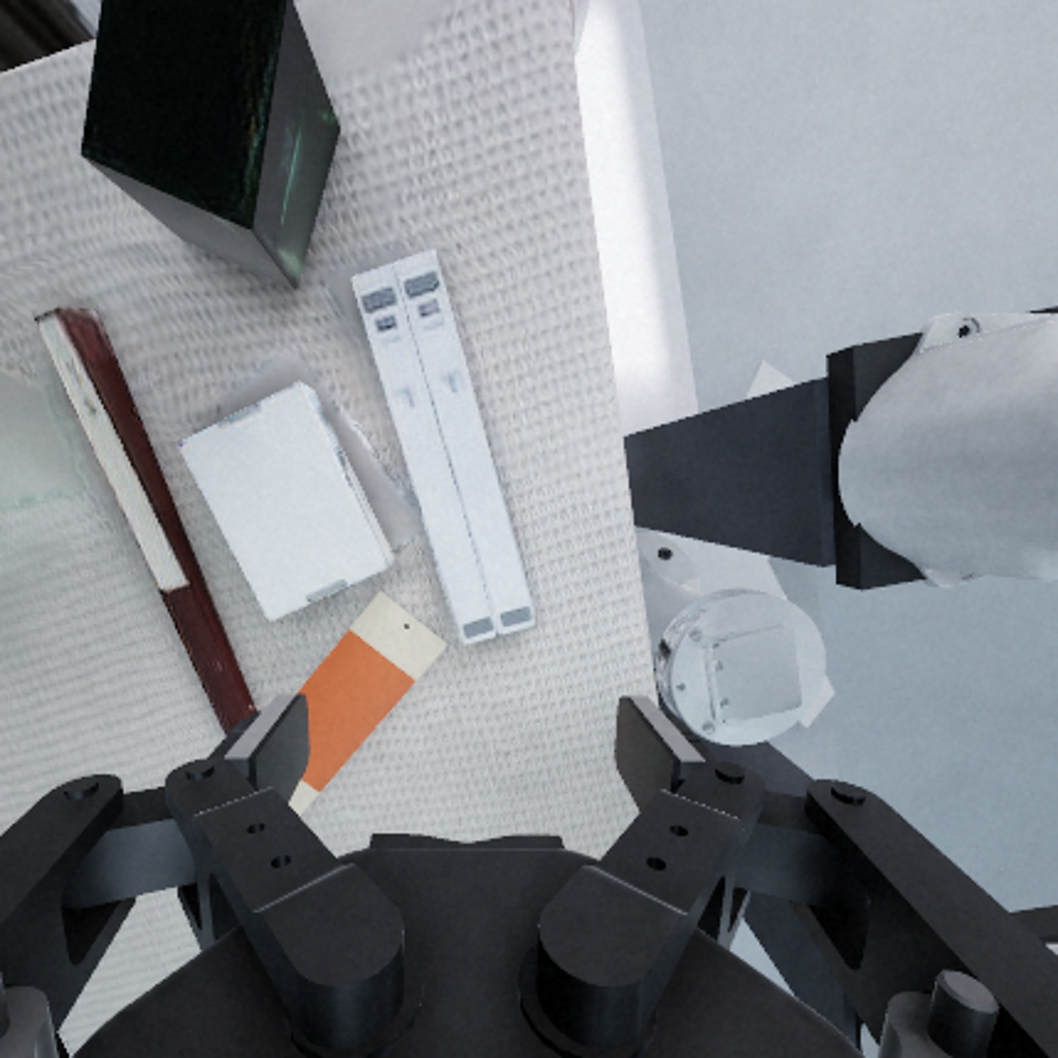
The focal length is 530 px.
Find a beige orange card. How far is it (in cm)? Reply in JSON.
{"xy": [348, 679], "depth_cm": 41.9}
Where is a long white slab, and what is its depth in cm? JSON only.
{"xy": [427, 415], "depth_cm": 36.9}
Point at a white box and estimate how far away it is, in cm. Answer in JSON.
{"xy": [279, 541], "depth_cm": 36.0}
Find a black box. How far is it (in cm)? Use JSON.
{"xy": [237, 171], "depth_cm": 26.0}
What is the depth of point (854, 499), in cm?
36.9
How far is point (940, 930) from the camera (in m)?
0.066
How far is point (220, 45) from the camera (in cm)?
25.5
